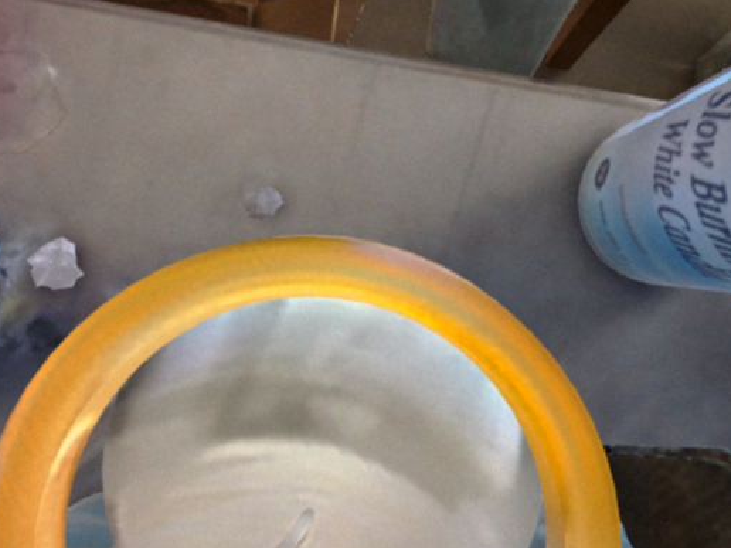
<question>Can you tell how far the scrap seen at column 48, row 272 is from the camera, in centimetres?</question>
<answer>19.7</answer>
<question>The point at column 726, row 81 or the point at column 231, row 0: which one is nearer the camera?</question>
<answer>point at column 726, row 81</answer>
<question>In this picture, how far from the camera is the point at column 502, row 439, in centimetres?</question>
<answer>7.6</answer>
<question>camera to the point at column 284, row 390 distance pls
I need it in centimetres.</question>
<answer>7.8</answer>
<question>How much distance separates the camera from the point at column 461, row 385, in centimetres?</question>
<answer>7.6</answer>
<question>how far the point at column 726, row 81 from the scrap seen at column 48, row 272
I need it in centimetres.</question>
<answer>23.1</answer>
